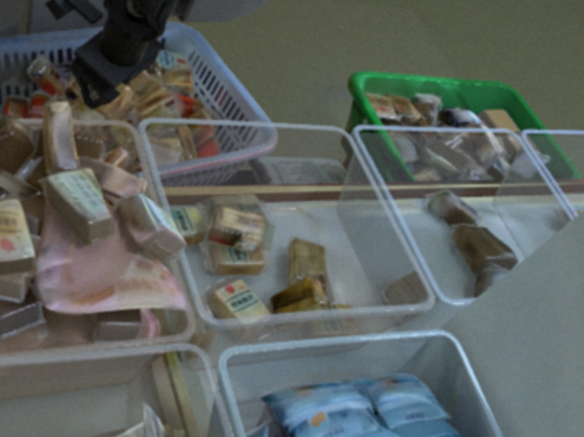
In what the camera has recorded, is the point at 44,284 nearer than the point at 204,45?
Yes

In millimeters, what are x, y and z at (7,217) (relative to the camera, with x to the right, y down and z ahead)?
(-258, -1, 645)

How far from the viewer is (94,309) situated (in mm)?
643

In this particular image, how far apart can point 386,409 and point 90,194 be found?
393 millimetres

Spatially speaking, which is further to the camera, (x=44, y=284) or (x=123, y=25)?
(x=123, y=25)

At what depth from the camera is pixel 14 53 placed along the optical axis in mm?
1126

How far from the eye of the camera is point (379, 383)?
82.2 centimetres

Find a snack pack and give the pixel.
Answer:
(13, 253)

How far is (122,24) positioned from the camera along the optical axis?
33.47 inches

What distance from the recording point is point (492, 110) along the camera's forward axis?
4.997 feet

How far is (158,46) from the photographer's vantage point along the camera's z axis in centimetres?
94.6

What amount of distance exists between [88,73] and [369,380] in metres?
0.508

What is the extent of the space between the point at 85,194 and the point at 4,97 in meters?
0.555

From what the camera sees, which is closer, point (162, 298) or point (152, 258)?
point (162, 298)

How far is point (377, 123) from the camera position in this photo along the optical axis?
4.277 feet

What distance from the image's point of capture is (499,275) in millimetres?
1086

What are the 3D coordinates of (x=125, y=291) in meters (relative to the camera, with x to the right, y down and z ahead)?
(-0.155, 0.068, 0.666)

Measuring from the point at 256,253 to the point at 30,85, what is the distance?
0.511 m
